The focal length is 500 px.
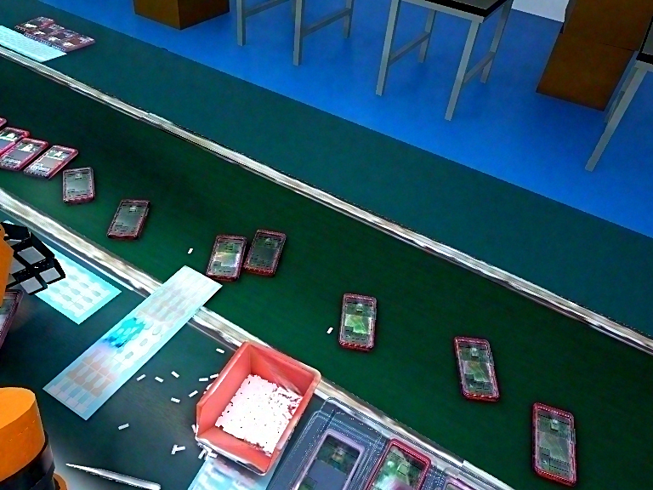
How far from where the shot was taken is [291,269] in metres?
1.03

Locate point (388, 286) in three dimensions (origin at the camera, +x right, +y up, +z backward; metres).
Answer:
(0.125, -0.084, -1.022)

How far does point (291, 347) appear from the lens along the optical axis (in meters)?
0.89

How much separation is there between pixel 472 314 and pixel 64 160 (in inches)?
39.34

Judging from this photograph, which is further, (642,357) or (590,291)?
(590,291)

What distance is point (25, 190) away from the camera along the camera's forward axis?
1129 millimetres

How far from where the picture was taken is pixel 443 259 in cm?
109.4

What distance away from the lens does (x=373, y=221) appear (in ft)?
3.80

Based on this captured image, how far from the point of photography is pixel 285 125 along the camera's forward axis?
1435 mm

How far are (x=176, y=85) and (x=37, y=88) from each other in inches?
15.30

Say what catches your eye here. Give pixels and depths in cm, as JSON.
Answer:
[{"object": "silver tweezers", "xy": [123, 478], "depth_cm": 69.4}, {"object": "red framed electronics", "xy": [466, 350], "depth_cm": 91.1}, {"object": "light blue sticker sheet", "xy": [110, 350], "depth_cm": 84.4}, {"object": "red plastic bin", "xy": [234, 448], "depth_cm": 72.4}]

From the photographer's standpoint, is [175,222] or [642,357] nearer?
[642,357]

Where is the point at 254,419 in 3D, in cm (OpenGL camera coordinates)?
(-11.0, -26.7, -76.8)

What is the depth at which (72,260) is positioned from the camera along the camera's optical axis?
984mm

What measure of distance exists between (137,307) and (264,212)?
36.7 centimetres

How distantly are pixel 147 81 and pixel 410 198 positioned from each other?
90.7 cm

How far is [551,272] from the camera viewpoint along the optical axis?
1090mm

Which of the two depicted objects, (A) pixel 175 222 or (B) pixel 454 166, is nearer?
(A) pixel 175 222
